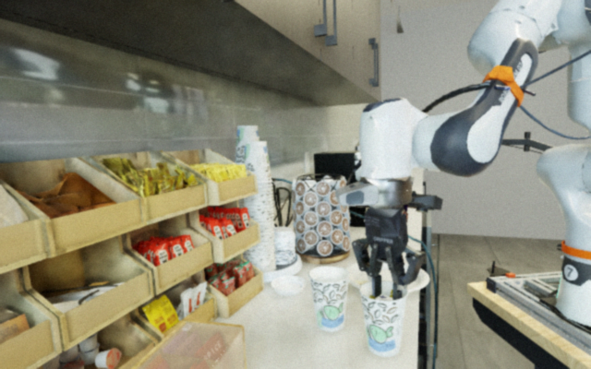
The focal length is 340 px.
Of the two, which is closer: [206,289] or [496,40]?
[496,40]

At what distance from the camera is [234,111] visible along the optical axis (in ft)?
3.88

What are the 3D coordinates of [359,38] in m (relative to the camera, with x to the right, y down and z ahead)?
(0.271, -0.618, 1.442)

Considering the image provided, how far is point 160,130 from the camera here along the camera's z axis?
2.803 ft

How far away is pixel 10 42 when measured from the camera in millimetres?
545

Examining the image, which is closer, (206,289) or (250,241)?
(206,289)

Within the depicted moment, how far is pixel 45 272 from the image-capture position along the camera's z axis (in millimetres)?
581

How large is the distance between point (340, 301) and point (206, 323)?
26.8 cm

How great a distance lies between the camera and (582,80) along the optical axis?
0.69 m

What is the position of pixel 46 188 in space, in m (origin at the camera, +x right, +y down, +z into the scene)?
(-0.431, 0.007, 0.591)

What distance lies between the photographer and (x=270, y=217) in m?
0.95

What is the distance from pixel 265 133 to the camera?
4.651 feet

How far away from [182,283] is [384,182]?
0.53 m

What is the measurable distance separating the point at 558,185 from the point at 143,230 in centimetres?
94.1

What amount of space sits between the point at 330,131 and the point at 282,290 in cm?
163.7

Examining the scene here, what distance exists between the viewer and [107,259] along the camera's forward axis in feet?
2.03

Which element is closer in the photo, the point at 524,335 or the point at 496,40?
the point at 496,40
